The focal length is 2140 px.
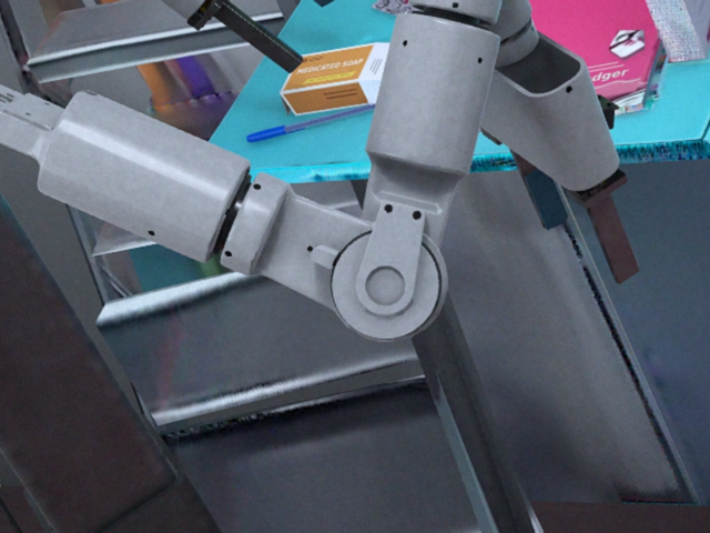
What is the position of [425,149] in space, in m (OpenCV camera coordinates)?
(0.046, -0.076, 1.394)

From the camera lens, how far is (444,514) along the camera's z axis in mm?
2737

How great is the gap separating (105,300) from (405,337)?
144.2 cm

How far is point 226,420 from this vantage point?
2.806m

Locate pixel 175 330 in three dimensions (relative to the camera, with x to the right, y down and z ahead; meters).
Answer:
(-0.228, 0.081, 2.717)

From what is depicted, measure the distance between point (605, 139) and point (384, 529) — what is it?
4.539 ft

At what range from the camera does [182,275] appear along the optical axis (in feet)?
9.822

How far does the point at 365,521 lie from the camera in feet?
9.217

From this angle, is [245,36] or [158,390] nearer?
[245,36]

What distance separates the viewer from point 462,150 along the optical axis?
4.613 ft

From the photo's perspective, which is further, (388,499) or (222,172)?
(388,499)

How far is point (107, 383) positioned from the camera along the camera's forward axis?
193.2 centimetres

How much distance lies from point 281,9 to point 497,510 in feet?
2.237

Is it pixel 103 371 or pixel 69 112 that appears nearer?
pixel 69 112

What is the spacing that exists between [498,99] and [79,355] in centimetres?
55.0

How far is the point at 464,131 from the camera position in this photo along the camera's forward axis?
4.607 feet

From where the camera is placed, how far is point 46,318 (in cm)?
187.7
